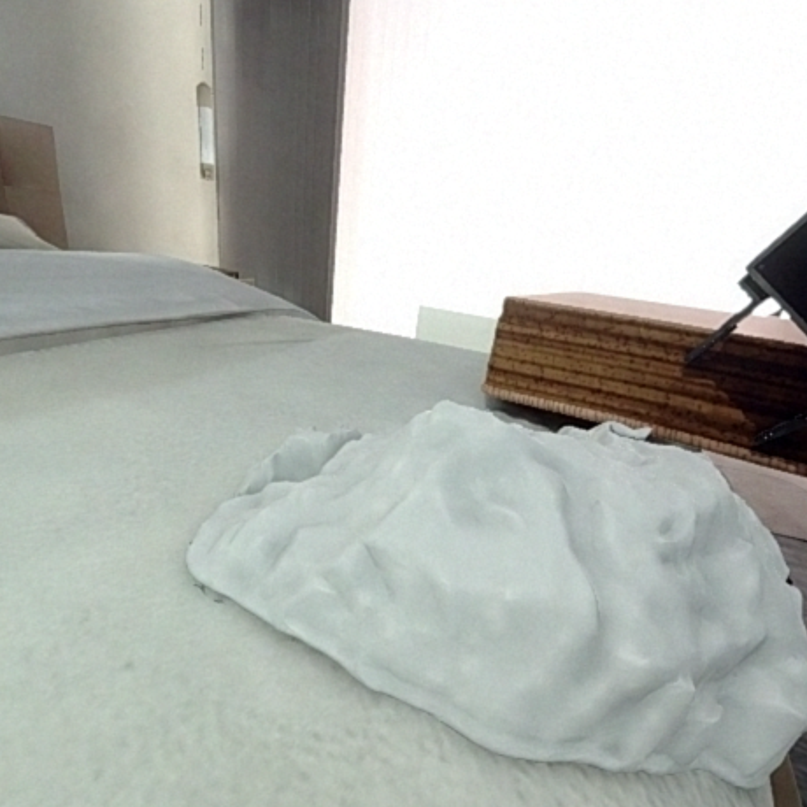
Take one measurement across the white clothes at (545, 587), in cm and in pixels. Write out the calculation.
True size ≈ 36.5 cm
Edges: (193, 541), (803, 622)
Size in the image = √((803 − 193)² + (622 − 541)²) = 615 px
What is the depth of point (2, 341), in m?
0.67
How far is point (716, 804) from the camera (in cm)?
25.8
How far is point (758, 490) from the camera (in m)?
1.67
